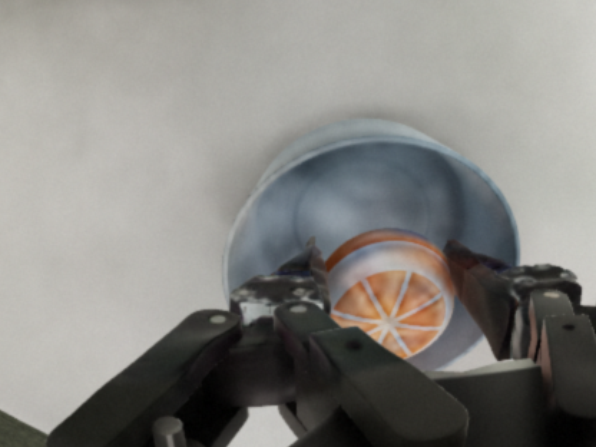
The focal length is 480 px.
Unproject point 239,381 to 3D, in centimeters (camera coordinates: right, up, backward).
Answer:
(-1.3, -3.5, -10.2)

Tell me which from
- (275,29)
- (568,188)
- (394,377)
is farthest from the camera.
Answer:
(568,188)

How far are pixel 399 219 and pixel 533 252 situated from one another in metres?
0.082

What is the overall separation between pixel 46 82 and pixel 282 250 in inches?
5.44

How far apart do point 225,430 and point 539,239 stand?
0.198 meters

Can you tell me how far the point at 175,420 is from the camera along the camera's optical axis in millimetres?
70

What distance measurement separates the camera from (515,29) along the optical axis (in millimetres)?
184

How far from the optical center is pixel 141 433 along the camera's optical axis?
67 mm

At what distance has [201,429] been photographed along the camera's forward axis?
0.312 ft

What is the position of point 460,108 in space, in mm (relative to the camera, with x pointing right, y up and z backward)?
(73, 51, -200)

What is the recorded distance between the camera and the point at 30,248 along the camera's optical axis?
0.762 ft

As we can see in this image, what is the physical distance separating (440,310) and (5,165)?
8.49 inches

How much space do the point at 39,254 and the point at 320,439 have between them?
0.220 meters

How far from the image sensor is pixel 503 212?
0.162 meters

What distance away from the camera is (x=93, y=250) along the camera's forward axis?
23.2 cm

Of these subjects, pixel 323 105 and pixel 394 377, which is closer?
pixel 394 377

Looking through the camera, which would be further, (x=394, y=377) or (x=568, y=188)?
(x=568, y=188)

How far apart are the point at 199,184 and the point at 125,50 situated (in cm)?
7.0

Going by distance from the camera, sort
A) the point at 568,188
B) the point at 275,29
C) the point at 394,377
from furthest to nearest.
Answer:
the point at 568,188 > the point at 275,29 > the point at 394,377

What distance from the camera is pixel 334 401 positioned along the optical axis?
7.9cm

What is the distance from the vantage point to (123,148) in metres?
0.208

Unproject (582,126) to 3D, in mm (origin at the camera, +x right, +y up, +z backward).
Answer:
(141, 44, -203)
